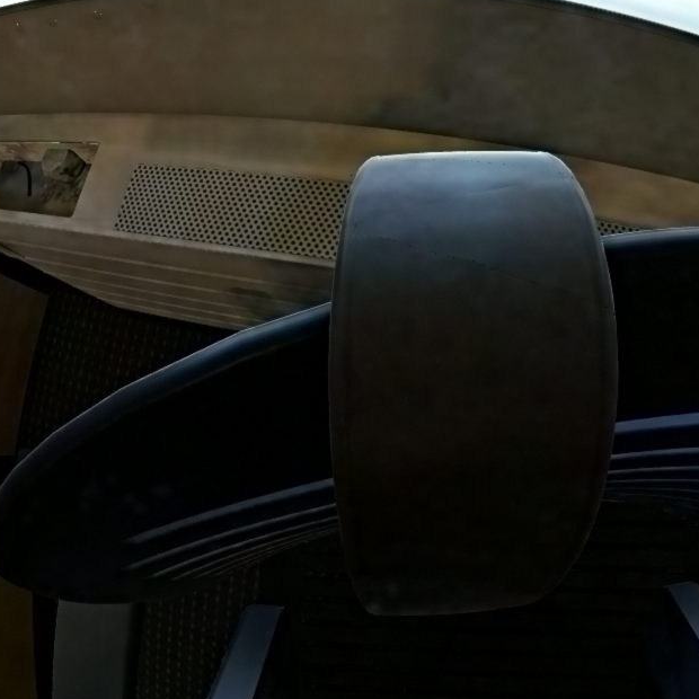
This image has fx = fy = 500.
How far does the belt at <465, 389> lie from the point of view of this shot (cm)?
Around 6.0 centimetres.
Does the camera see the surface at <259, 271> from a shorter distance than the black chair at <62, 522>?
No.
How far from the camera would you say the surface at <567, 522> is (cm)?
Looks like 6.4 centimetres.
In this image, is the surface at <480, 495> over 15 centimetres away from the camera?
No.
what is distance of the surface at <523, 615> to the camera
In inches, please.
18.1 inches or so.
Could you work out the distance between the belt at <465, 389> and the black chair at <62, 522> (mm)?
approx 84 millimetres
